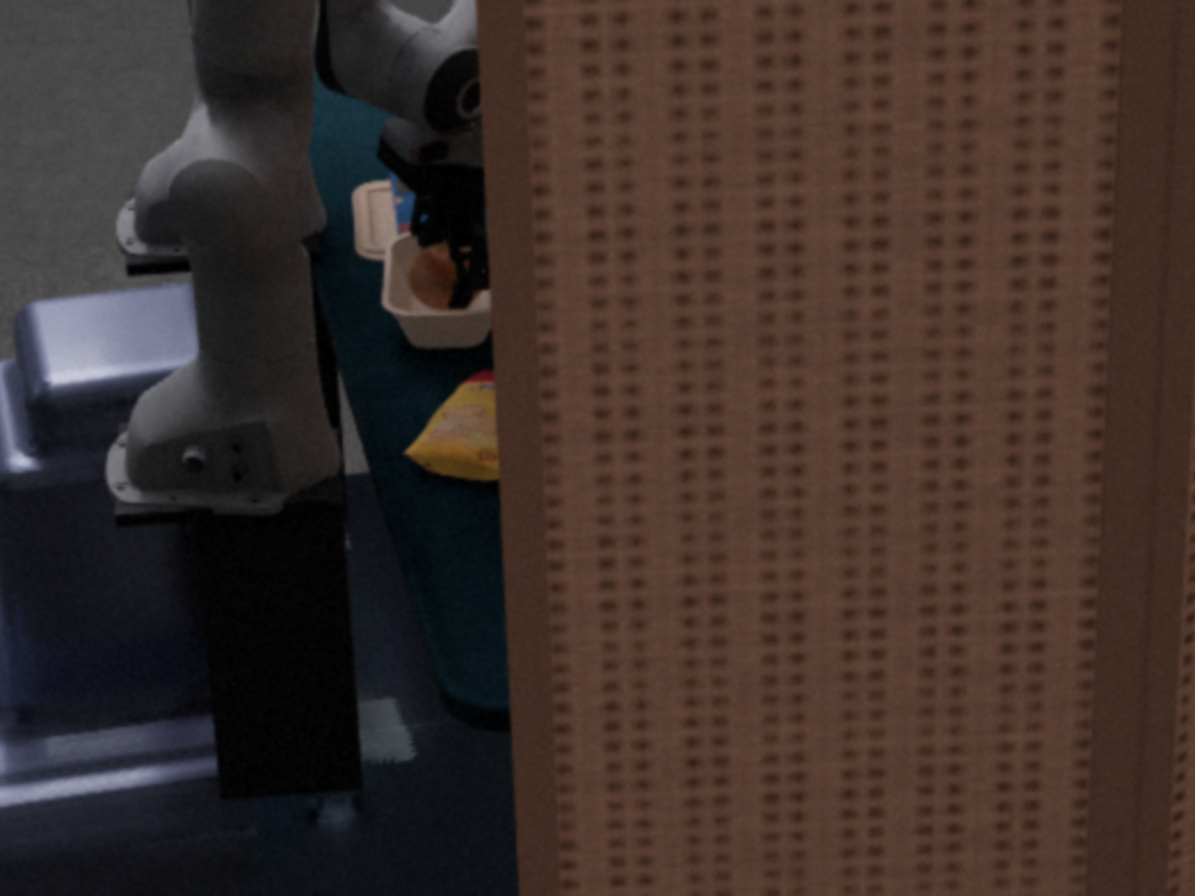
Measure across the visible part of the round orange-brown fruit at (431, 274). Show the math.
Physical size ≈ 6.4 cm
Edge pixels: (431, 245), (431, 308)
Apparent size = 308 − 245 = 63 px
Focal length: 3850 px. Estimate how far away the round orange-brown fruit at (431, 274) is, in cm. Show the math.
Distance = focal length × physical size ÷ apparent size = 3850 × 6.4 ÷ 63 = 391.1 cm
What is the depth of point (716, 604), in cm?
297.2
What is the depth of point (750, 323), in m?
2.851
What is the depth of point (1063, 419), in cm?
289.7
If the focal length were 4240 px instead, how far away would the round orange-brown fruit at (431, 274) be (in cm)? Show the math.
Distance = focal length × physical size ÷ apparent size = 4240 × 6.4 ÷ 63 = 430.7 cm
